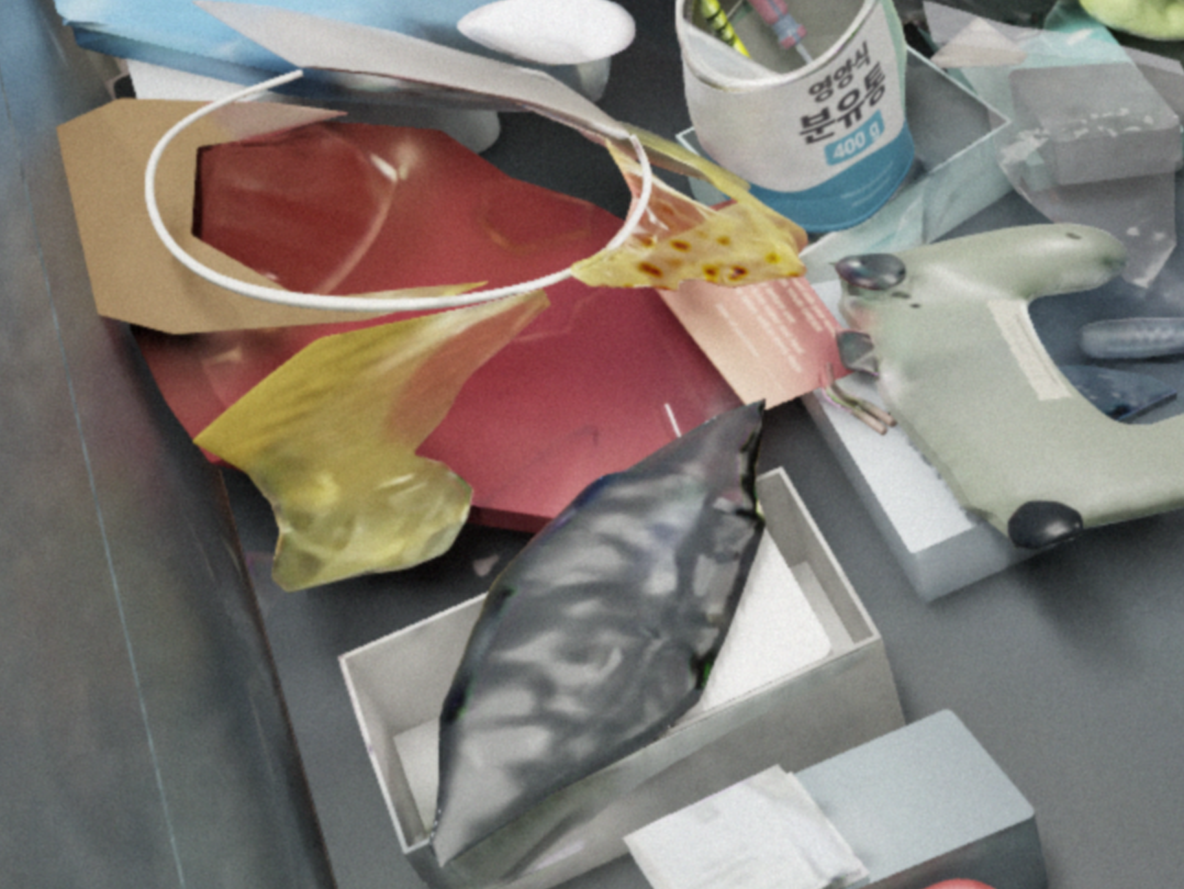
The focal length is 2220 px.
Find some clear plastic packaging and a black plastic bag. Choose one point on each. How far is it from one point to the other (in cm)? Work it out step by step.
Clear plastic packaging: pixel (1111, 118), depth ≈ 97.6 cm
Black plastic bag: pixel (544, 704), depth ≈ 83.0 cm
Difference across the image ≈ 34.5 cm
Depth difference = 97.6 − 83.0 = 14.6 cm
Total distance = √(difference across the image² + depth difference²) = √(34.5² + 14.6²) = 37.5 cm
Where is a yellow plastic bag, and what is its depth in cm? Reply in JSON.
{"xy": [362, 463], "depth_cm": 90.9}
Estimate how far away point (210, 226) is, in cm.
97.9
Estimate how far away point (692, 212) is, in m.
0.885
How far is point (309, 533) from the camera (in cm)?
92.0
